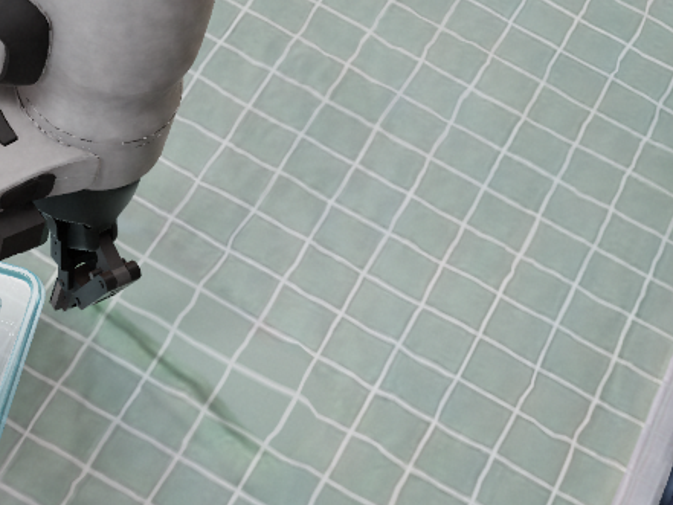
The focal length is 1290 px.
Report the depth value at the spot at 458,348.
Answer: Approx. 37.7 in
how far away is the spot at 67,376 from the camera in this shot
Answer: Approx. 35.1 in
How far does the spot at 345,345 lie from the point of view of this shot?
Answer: Approx. 37.1 in
